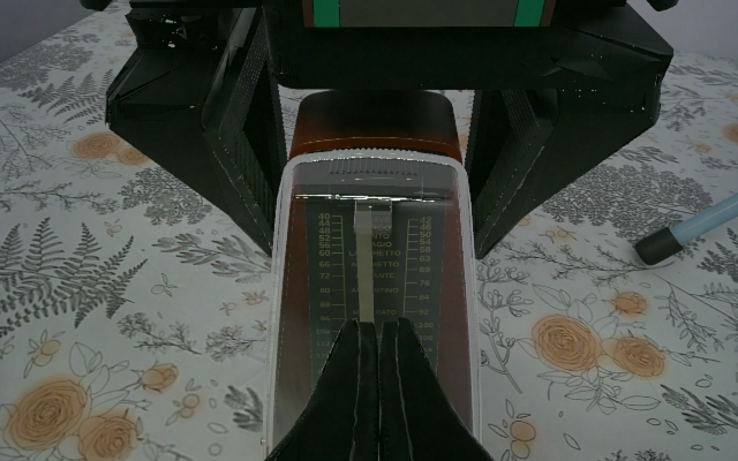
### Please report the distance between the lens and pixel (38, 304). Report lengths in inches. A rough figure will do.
That's 13 inches.

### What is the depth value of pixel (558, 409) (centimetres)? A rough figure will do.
The camera is 28 centimetres from pixel (558, 409).

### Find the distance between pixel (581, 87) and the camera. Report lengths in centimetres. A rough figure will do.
I'd estimate 9 centimetres.

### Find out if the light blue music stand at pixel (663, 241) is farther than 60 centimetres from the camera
No.

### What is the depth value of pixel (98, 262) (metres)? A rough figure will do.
Looks like 0.36 metres.

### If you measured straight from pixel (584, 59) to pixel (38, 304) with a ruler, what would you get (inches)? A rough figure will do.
Just about 14 inches.

